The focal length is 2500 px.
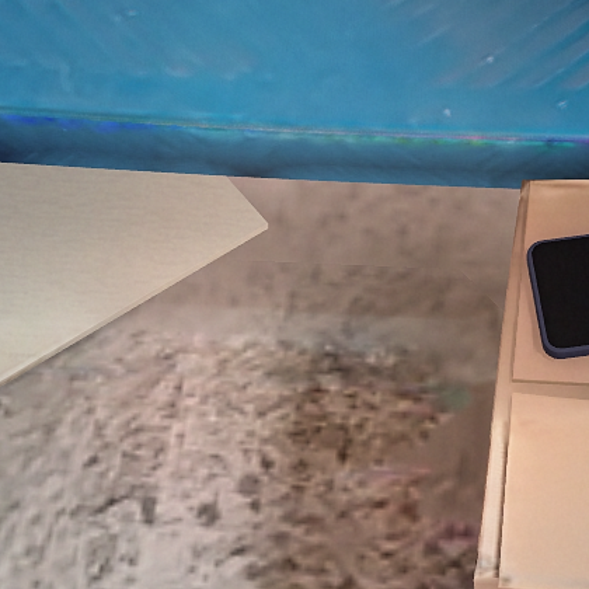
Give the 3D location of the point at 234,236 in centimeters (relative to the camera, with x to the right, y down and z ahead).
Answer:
(-3.6, -3.5, 150.6)

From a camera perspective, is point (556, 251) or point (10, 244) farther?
point (10, 244)

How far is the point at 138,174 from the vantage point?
153.5 cm

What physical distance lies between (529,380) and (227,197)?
1.128 feet

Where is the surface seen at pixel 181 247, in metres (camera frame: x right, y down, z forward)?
(-0.068, -0.028, 1.504)

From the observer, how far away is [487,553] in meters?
1.187

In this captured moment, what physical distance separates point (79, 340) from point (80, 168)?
0.387ft

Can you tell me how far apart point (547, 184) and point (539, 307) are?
0.079m

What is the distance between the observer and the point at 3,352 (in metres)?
1.476

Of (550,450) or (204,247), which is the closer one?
(550,450)

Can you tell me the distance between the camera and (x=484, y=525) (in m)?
1.195

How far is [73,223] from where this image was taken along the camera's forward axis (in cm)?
151.9

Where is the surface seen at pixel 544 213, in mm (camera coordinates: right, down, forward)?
(128, -41, 1281)

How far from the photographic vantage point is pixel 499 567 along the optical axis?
3.871ft

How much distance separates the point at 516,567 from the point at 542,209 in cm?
20.2

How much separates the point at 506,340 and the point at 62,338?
13.17 inches

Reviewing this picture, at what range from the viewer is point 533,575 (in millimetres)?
1176

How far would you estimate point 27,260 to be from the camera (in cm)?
150.8

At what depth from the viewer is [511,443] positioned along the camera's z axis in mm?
1214

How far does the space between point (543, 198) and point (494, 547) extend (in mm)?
199

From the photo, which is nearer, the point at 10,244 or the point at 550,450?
the point at 550,450
